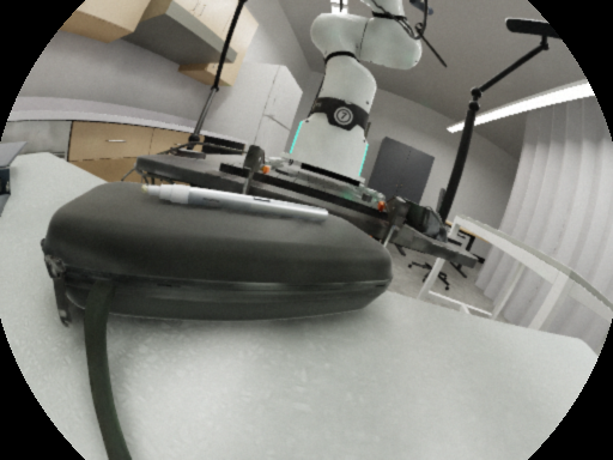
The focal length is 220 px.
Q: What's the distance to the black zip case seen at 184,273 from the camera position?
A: 8.2 cm
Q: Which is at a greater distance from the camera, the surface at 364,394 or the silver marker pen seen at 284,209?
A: the silver marker pen seen at 284,209
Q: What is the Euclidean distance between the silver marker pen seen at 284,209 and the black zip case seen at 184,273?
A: 7.9 cm
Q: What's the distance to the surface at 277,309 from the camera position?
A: 11.3 cm
